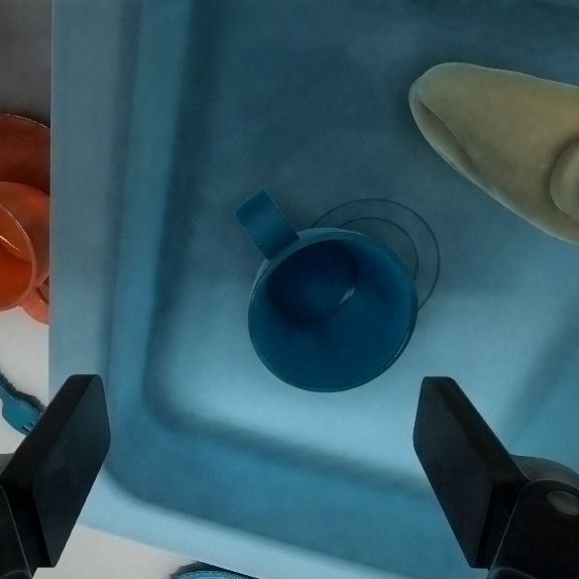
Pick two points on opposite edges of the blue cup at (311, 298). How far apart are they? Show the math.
Actual size ≈ 5.5 cm
Edges: (276, 376), (343, 229)
Size in pixels = √((343 − 276)² + (376 − 229)²) = 162 px
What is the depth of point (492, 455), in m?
0.086
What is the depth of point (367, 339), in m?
0.183
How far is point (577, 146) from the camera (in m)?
0.090
